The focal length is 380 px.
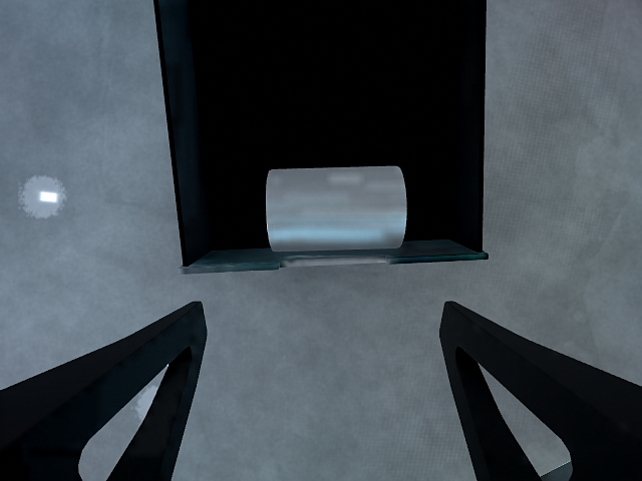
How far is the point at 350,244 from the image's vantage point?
0.168 meters

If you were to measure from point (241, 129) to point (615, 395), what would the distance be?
0.572 feet

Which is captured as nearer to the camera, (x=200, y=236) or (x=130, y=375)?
(x=130, y=375)

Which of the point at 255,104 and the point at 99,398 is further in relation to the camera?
the point at 255,104

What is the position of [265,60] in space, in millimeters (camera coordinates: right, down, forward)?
(-27, -88, 184)

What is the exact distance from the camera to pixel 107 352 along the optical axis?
0.259 feet

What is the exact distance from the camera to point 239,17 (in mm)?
181

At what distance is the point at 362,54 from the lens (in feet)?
0.603

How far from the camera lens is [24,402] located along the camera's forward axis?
2.35 inches

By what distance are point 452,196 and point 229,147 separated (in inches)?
4.52

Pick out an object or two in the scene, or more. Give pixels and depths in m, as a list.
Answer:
- white roll [336,212]: 0.159 m

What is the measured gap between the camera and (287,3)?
180mm

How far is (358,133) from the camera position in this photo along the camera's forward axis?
19.0 cm

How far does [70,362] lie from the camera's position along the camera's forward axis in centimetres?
7.4

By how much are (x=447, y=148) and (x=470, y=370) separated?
0.120 m

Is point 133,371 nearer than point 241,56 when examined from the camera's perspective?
Yes

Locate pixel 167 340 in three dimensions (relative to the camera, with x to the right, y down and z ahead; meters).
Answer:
(-0.038, 0.025, 0.094)
